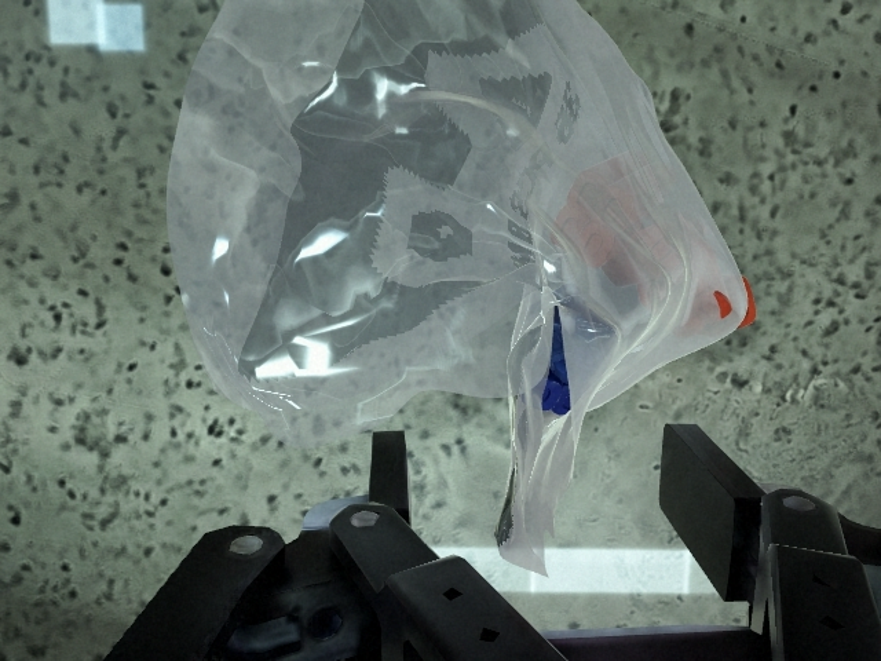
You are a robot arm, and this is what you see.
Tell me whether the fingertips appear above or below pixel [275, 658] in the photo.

above

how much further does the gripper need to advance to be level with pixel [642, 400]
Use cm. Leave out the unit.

4.9

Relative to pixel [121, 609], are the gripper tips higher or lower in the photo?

higher

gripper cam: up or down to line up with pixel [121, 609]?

down

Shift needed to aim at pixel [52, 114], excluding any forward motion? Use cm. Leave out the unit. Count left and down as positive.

[12.7, -8.0]

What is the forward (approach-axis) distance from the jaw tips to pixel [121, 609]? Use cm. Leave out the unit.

3.8

